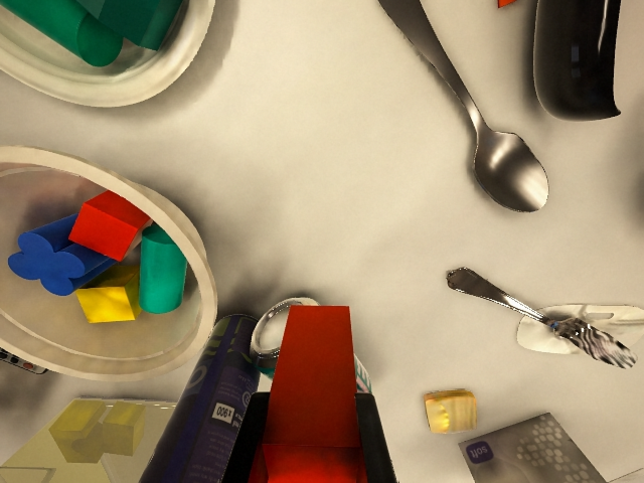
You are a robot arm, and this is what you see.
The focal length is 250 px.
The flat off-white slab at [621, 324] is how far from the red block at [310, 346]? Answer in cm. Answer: 33.1 cm.
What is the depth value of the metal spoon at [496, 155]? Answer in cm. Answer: 17.3 cm.
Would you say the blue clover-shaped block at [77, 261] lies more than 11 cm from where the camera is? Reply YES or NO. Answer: YES.
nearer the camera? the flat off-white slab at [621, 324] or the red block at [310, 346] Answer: The red block.
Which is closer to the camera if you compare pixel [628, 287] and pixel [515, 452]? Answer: Pixel [628, 287].
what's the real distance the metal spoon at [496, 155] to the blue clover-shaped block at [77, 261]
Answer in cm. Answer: 27.4 cm.
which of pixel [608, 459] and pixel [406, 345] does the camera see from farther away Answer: Pixel [608, 459].
